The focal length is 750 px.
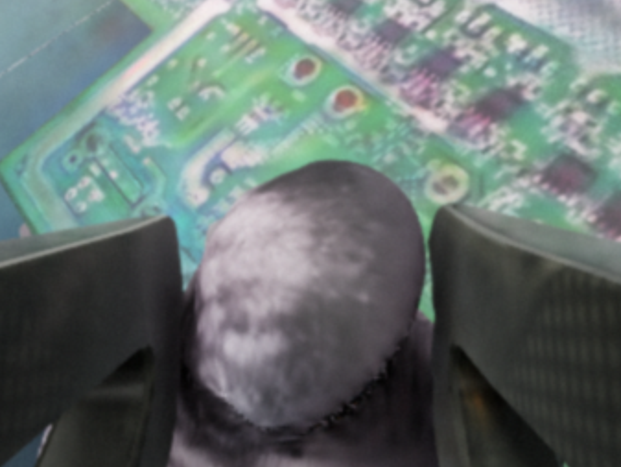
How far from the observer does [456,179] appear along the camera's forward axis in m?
0.171

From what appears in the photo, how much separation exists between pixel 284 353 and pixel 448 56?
148 mm

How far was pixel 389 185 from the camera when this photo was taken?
6.4 centimetres

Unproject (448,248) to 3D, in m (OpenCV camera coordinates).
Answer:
(0.012, 0.001, 0.062)

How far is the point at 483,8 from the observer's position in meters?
0.193

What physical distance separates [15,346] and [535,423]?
0.027 m

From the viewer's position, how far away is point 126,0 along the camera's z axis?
25.2 cm

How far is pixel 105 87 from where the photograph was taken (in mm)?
233

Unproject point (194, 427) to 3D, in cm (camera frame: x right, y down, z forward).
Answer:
(-1.1, 1.8, 7.2)

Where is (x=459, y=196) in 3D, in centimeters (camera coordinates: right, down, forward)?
(3.4, -0.8, 16.9)

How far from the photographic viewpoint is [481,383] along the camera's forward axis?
62 mm

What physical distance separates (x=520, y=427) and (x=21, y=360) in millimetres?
39

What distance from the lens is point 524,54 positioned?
0.181 metres

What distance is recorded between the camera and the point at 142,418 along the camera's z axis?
0.061 m

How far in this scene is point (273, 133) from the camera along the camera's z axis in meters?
0.198
